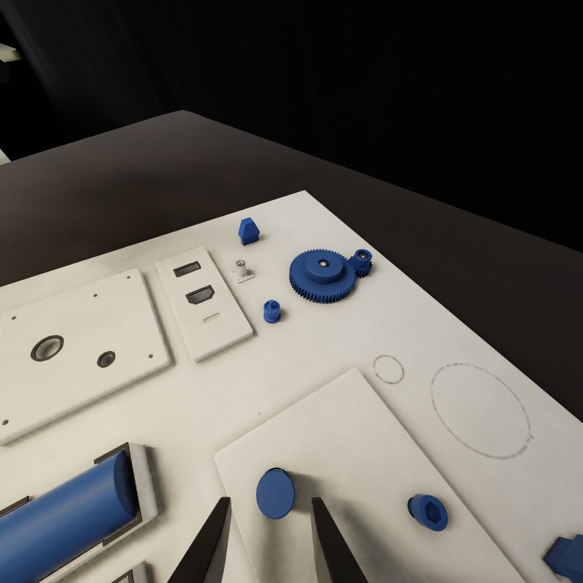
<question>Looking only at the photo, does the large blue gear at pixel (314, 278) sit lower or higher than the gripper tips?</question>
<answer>higher</answer>
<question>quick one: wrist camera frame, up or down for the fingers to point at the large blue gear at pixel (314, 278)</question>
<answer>up</answer>
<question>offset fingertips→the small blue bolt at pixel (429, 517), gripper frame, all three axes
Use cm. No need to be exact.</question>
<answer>right 7 / down 2 / forward 1</answer>
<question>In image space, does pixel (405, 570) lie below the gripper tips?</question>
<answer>yes</answer>
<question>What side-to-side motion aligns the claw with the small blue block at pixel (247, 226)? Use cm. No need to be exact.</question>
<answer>left 3</answer>
